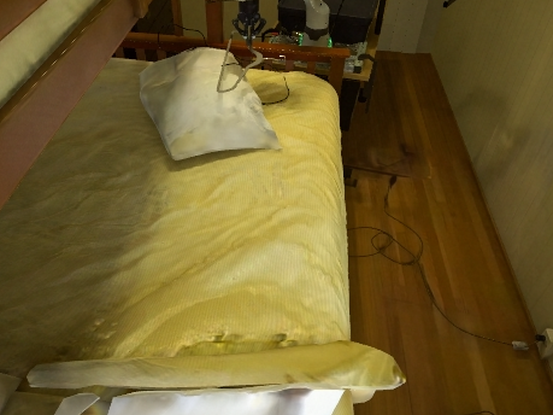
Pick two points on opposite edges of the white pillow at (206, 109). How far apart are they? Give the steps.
True span ≈ 37.8 cm
Endpoints: (159, 132), (252, 89)
Span in the image = √((252 − 159)² + (132 − 89)²) = 102 px
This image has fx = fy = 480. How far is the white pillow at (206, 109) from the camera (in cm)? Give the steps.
Distance = focal length × true span ÷ span in the image = 480 × 37.8 ÷ 102 = 177.9 cm
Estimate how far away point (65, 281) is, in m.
1.340
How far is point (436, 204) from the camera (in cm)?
281.8
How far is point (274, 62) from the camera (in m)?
2.449
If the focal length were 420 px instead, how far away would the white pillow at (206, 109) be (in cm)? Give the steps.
Distance = focal length × true span ÷ span in the image = 420 × 37.8 ÷ 102 = 155.6 cm
